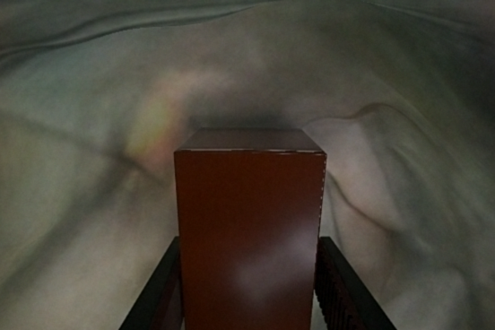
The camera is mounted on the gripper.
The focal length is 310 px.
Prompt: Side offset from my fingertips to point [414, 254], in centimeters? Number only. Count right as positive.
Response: +8.8

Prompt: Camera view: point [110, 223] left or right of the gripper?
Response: left

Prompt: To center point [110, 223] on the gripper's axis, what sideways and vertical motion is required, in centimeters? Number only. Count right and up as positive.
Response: [-6.7, +1.3]

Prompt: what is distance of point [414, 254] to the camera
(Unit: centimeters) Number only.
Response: 17.0

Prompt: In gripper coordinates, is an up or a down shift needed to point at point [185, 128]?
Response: up

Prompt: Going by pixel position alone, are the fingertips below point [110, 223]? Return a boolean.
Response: true

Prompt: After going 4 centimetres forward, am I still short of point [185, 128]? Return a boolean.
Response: false

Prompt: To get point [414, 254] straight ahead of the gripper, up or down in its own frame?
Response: down

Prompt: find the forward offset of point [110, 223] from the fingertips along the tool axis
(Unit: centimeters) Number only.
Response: 0.9

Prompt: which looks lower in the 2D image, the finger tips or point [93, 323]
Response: point [93, 323]

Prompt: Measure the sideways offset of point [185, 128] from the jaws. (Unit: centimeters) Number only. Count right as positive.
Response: -3.1

